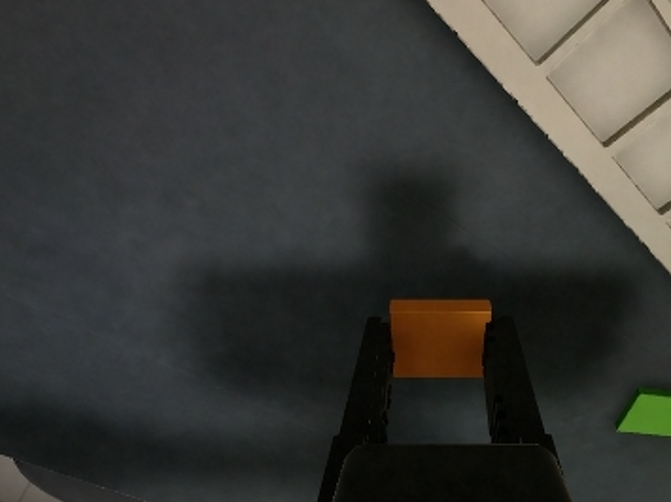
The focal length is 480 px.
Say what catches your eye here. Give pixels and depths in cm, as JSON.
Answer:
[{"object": "orange square tile", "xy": [414, 331], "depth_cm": 12.5}]

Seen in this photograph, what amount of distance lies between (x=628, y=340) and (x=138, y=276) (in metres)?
0.180

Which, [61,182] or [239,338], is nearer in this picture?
[61,182]

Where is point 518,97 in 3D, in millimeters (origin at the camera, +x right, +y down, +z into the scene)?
(48, -39, 117)

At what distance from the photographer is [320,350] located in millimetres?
195

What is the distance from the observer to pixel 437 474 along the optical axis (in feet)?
0.153

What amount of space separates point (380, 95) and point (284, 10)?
1.18 inches

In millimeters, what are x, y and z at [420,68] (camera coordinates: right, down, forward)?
(24, -47, 125)

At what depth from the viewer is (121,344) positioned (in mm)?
211

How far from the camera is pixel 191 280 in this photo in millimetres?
184

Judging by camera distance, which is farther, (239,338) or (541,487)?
(239,338)

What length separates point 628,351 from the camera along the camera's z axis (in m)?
0.167

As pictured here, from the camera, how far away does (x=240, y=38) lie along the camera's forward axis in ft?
0.430

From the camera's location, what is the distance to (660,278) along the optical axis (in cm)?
14.6

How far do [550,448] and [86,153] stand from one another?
0.490 ft

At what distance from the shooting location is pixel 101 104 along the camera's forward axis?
0.493 feet

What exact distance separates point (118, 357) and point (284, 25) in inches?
6.00
